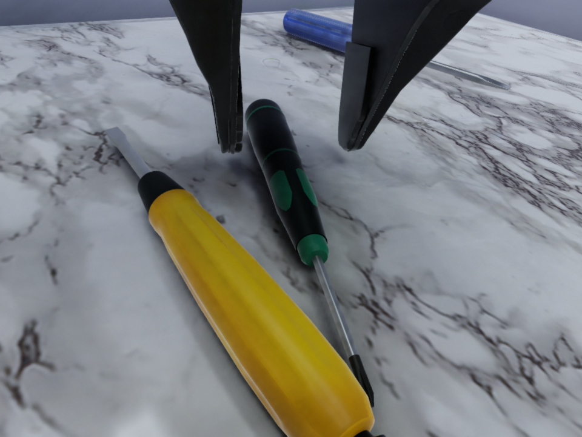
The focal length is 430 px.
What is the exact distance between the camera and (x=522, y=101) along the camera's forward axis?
0.30 metres

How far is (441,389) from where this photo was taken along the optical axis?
0.11 meters

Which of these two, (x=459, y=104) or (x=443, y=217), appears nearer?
(x=443, y=217)

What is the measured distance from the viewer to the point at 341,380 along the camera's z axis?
0.09 meters

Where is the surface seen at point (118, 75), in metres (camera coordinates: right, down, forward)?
(-0.102, -0.084, 0.260)

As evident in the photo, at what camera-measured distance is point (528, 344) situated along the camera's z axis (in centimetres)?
12.5

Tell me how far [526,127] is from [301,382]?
0.795 feet

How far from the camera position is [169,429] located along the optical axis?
0.10 meters

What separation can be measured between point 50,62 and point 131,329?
0.22 m

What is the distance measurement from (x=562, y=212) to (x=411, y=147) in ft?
0.25

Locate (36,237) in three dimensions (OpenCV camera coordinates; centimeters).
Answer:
(-8.1, 0.6, 14.2)

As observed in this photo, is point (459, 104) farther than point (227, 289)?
Yes

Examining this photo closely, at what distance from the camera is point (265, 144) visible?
17.8cm

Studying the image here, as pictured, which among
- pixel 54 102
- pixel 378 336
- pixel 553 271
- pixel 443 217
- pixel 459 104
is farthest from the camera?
pixel 459 104

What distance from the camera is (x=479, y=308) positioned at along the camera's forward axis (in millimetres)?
135

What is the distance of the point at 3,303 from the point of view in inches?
4.71

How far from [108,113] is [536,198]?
208 mm

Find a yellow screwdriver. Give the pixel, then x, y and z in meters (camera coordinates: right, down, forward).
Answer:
[287,372], at (-0.001, 0.032, 0.089)
